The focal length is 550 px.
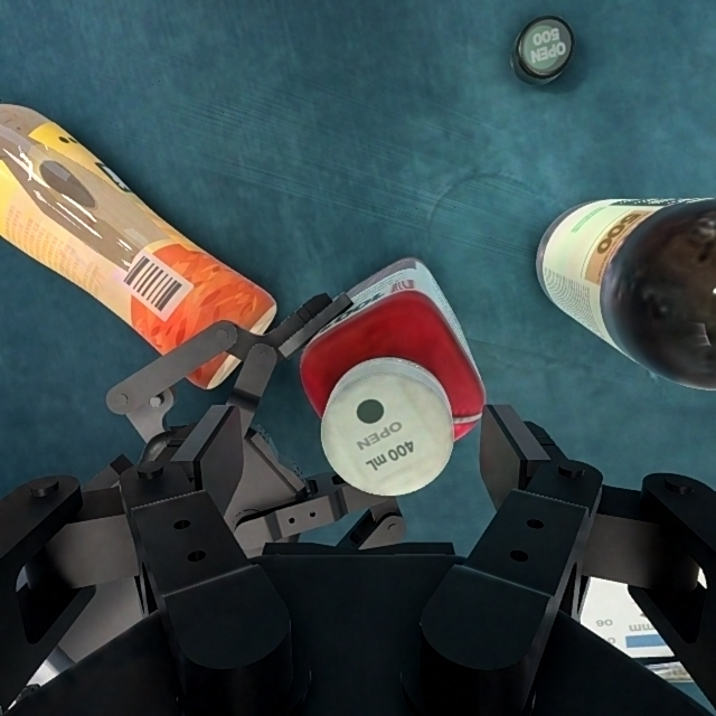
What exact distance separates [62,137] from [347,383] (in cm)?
23.9

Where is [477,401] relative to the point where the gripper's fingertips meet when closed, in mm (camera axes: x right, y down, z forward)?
(42, -7, 43)

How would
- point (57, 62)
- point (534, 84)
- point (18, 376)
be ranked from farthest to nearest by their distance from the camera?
point (18, 376), point (57, 62), point (534, 84)

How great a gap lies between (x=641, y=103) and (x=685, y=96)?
2.2 centimetres

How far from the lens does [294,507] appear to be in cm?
23.0

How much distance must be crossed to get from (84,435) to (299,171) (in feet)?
0.771

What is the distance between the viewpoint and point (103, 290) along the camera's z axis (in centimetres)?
29.3

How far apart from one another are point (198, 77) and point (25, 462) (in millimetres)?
290

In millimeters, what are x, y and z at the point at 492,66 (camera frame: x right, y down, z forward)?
(74, -160, 301)

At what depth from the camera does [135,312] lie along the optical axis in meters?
0.293

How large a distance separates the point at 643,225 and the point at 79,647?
0.839 ft

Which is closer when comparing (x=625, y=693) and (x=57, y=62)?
(x=625, y=693)

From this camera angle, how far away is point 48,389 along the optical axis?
378 millimetres

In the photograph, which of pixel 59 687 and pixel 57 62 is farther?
pixel 57 62

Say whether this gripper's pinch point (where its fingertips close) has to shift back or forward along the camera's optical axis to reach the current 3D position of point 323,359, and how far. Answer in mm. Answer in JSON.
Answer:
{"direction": "forward", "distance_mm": 40}

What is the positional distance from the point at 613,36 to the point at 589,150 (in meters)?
0.057

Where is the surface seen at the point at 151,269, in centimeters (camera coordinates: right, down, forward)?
(-10.8, -4.7, 28.7)

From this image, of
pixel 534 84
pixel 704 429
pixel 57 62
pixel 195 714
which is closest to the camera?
pixel 195 714

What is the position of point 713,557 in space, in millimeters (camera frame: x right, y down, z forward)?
(55, 31, 85)

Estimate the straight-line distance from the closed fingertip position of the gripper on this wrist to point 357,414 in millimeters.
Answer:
9

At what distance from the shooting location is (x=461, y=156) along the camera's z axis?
1.031 feet

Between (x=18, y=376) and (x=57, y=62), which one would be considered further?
(x=18, y=376)

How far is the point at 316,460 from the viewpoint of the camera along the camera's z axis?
37.3 cm

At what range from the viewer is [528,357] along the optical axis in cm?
34.1

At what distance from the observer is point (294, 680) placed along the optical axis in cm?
6.2

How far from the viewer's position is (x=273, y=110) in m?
0.317

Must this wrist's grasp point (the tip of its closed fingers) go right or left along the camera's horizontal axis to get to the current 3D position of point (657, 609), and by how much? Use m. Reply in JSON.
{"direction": "right", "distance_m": 0.054}
